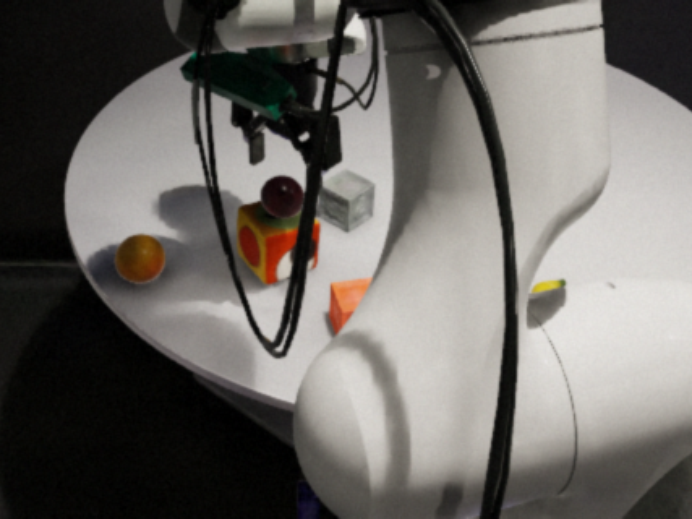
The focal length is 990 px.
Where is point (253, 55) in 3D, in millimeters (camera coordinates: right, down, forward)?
(-98, -215, 1046)

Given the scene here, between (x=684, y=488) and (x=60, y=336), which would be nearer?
(x=684, y=488)

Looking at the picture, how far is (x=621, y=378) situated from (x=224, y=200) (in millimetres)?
926

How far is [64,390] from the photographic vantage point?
2059mm

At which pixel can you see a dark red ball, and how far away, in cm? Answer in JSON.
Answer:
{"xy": [284, 188], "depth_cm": 117.6}

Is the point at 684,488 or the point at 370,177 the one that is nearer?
the point at 370,177

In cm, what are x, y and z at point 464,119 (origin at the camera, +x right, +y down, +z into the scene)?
(5.5, -6.6, 46.7)

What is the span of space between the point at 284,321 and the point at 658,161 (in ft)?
3.45

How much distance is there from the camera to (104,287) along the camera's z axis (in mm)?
1213

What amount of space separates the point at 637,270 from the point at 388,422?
894 millimetres

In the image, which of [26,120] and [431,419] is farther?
[26,120]

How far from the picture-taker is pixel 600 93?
48.4 cm

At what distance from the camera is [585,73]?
18.57 inches

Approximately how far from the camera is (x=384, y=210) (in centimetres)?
136.9

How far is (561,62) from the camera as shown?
46.2 cm

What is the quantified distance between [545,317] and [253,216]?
72.6 cm

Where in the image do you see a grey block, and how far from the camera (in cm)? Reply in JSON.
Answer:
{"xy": [357, 197], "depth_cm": 130.3}

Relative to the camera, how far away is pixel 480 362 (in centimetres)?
47.5

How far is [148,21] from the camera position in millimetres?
1956
